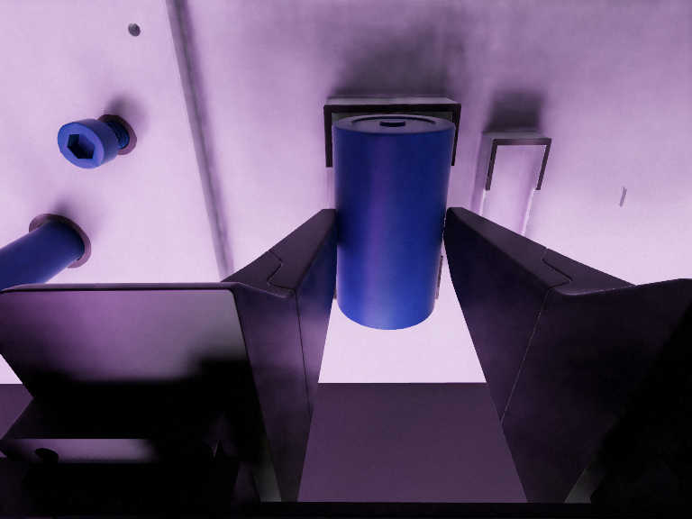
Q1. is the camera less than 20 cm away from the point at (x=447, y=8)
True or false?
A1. true

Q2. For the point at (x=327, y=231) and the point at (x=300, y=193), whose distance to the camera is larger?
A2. I'd go with the point at (x=300, y=193).

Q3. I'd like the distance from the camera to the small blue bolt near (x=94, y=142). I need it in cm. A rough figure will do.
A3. It's about 11 cm away.

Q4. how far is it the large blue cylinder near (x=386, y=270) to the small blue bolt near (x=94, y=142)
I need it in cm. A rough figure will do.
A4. ~9 cm

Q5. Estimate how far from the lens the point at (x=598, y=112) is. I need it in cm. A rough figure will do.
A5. Roughly 13 cm from the viewpoint.

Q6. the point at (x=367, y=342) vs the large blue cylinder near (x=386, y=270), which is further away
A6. The point at (x=367, y=342).

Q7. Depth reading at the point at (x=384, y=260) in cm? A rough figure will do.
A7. Its depth is about 10 cm.

